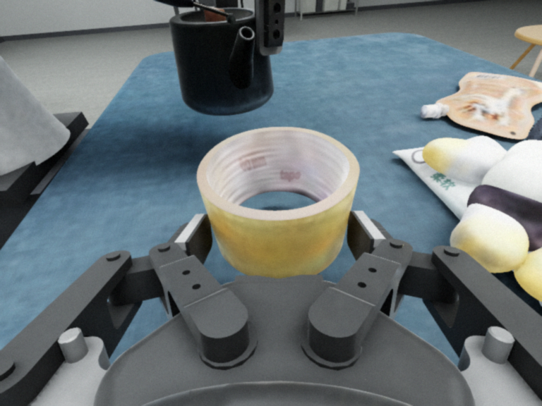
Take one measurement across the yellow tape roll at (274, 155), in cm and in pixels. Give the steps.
Actual span ≈ 7.5 cm
Edges: (204, 202), (352, 202)
Span in the image = 352 − 204 = 148 px
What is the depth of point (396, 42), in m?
0.615
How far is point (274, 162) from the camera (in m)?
0.188
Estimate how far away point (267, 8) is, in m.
0.181
